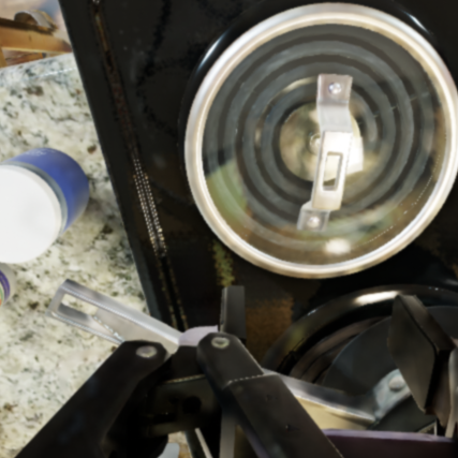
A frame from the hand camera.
Prompt: Please report the distance between the fingertips and the glass lid at pixel (292,120).
Response: 15.4 cm

Prompt: How far is the blue jar at pixel (61,172) in front of your fingers, counting only the direction they point?
Response: 18.5 cm

Prompt: how far left or right do the fingers have to go to be in line with the blue jar at pixel (61,172)
Response: 15.4 cm left

